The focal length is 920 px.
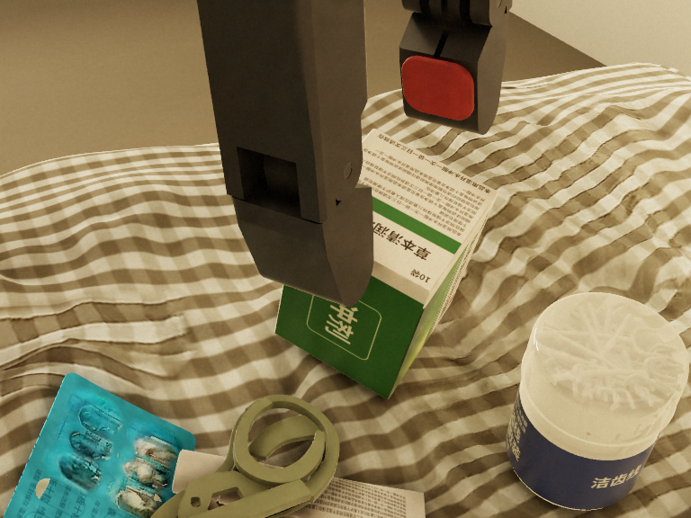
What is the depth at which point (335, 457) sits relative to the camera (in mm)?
412

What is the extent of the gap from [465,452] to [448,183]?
0.426 feet

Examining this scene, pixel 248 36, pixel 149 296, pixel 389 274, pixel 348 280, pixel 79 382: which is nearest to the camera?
pixel 248 36

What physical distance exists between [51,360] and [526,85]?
40.5cm

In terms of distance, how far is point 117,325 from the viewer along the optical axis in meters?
0.454

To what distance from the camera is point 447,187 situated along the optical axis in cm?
41.9

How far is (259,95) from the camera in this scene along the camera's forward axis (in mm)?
289

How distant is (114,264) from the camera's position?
18.66 inches

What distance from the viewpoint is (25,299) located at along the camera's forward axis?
17.54 inches

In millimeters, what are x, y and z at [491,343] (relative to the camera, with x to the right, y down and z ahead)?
(78, 45, 497)

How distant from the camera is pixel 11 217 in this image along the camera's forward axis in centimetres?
50.2

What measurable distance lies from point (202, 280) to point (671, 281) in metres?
0.261

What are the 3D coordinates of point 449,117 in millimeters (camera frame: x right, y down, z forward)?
(47, -65, 424)

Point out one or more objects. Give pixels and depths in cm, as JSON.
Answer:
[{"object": "plastic jar", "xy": [564, 407], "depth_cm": 36.6}]

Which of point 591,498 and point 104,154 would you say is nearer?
point 591,498

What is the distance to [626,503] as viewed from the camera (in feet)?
1.370

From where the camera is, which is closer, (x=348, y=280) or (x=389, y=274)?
(x=348, y=280)

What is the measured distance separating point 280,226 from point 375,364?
13.1cm
